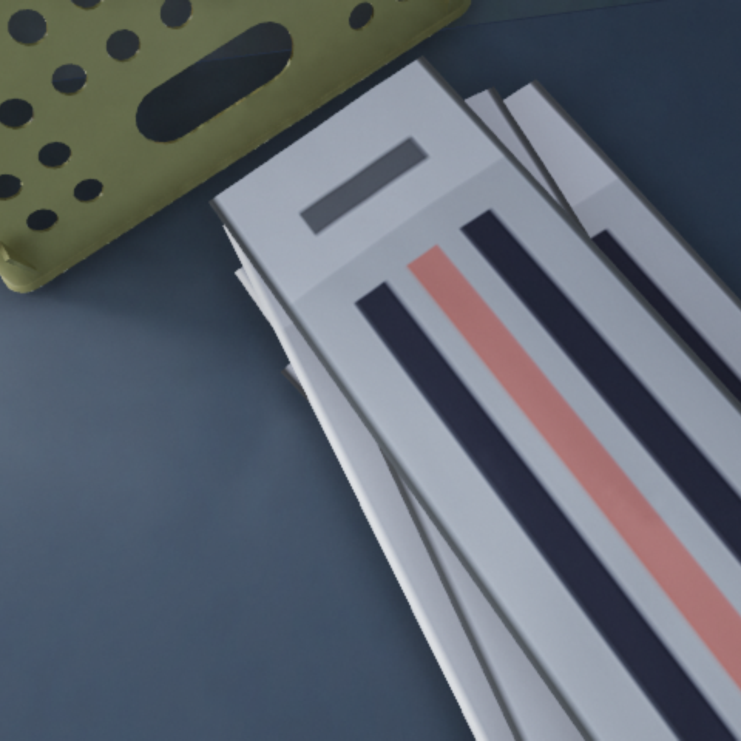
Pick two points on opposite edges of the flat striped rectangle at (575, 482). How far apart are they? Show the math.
Actual span ≈ 6.4 cm
Edges: (471, 578), (705, 365)
Span in pixels = √((705 − 471)² + (578 − 365)²) = 316 px
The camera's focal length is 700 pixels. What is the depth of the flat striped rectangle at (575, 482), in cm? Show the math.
Distance = focal length × actual span ÷ span in pixels = 700 × 6.4 ÷ 316 = 14.2 cm
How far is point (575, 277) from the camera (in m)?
0.15
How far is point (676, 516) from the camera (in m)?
0.13
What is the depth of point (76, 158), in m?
0.18
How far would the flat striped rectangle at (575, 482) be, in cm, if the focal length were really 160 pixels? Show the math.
Distance = focal length × actual span ÷ span in pixels = 160 × 6.4 ÷ 316 = 3.2 cm
